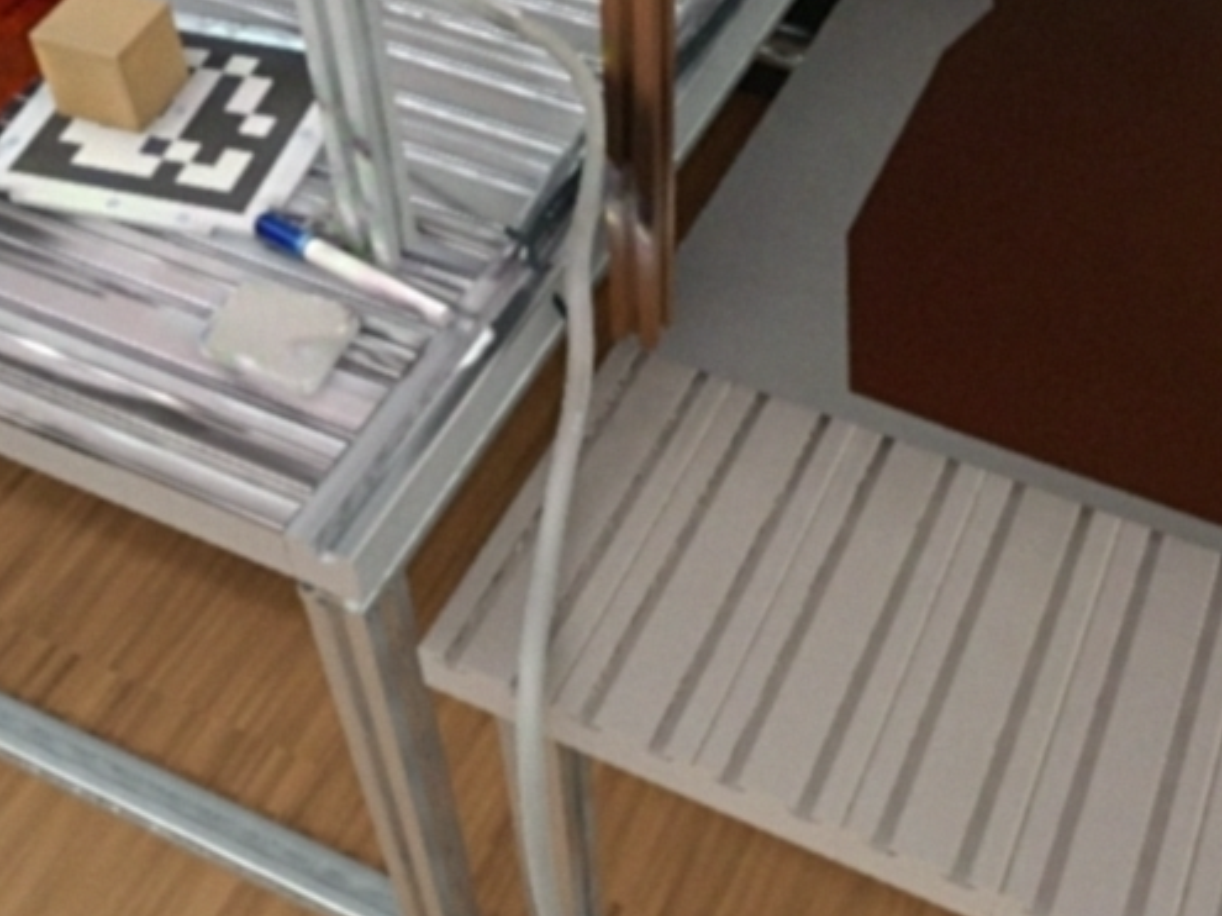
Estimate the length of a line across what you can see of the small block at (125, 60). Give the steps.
Real span ≈ 9.5 cm
Endpoints: (30, 36), (189, 76)
Span in pixels = √((189 − 30)² + (76 − 36)²) = 164 px
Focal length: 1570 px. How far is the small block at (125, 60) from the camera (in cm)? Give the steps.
Distance = focal length × real span / span in pixels = 1570 × 9.5 / 164 = 90.9 cm
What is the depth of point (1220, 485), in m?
0.904
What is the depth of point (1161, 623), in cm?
84.4
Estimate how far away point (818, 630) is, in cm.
83.9
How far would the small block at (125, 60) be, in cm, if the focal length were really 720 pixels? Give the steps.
Distance = focal length × real span / span in pixels = 720 × 9.5 / 164 = 41.7 cm
